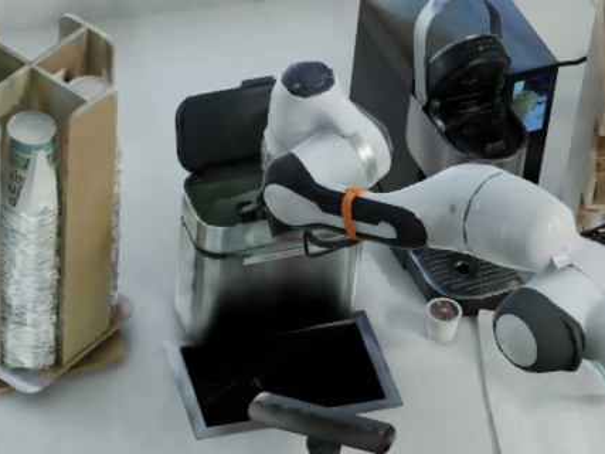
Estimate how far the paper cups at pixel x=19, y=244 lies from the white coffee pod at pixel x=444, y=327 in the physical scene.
Best guess: 0.63 m.
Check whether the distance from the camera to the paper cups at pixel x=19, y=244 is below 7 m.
yep
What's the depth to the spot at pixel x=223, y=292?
It's 3.78 m away.
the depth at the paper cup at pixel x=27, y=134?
About 3.51 m.
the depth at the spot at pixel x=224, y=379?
Around 3.94 m.
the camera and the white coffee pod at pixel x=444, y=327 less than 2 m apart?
nope
